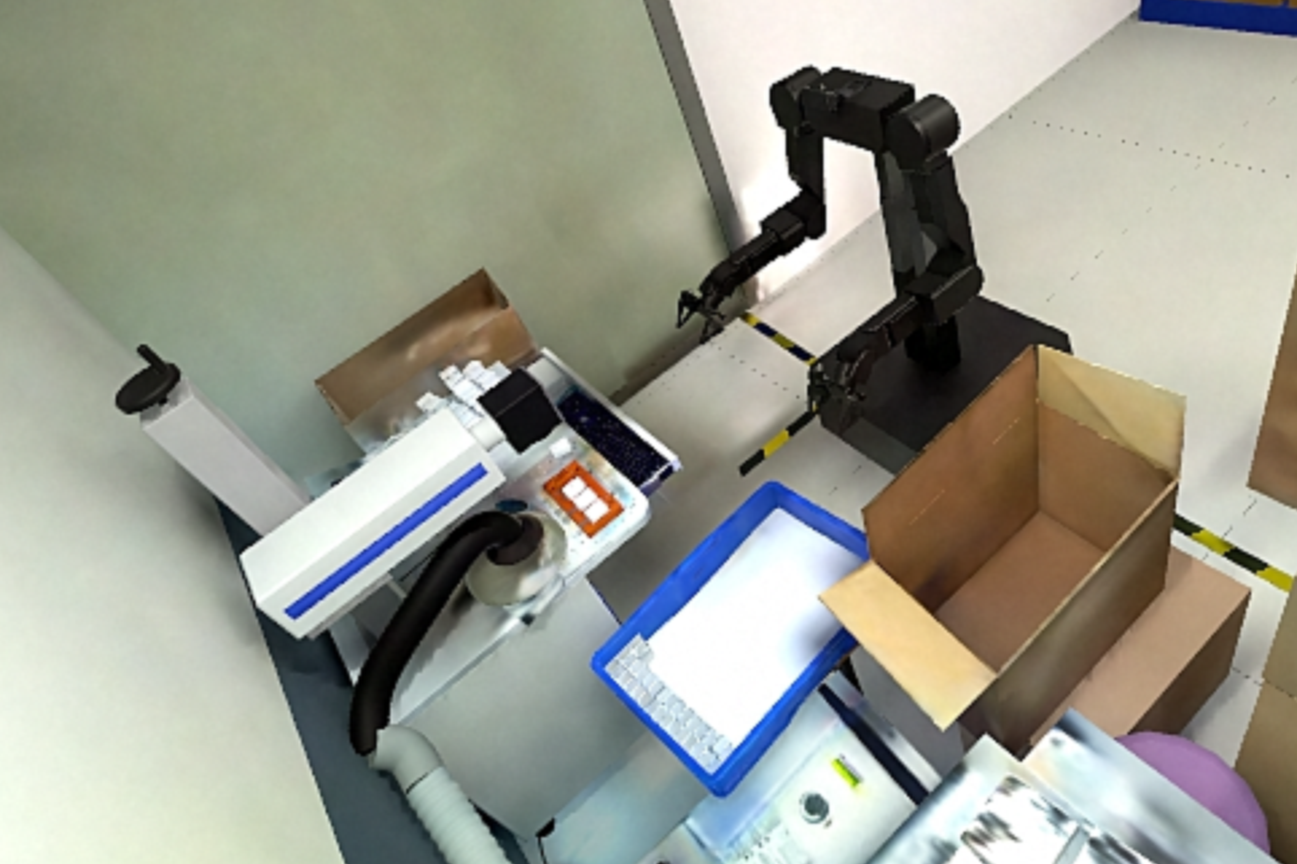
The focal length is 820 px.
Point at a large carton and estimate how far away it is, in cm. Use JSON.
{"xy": [1040, 493], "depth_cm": 186.0}
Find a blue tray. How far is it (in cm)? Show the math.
Pixel: (757, 652)
Opposite edges: (682, 562), (815, 689)
Size in pixels = √((815 − 682)² + (689 − 562)²) = 184 px
Physical size ≈ 41.1 cm
Depth = focal length × physical size ÷ size in pixels = 820 × 41.1 ÷ 184 = 183.2 cm
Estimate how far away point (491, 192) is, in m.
2.545
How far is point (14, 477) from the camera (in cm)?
111.3
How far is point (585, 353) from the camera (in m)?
3.019
